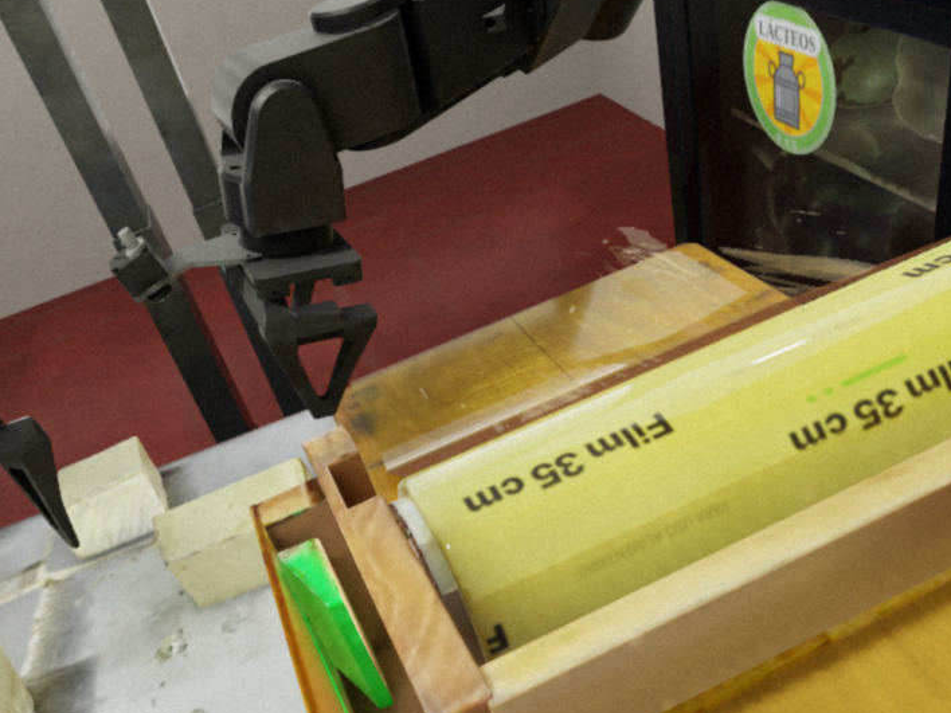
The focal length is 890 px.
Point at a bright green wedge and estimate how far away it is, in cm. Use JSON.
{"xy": [313, 595], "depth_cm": 40.3}
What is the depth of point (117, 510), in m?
0.710
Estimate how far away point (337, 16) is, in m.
0.477
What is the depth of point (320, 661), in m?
0.390
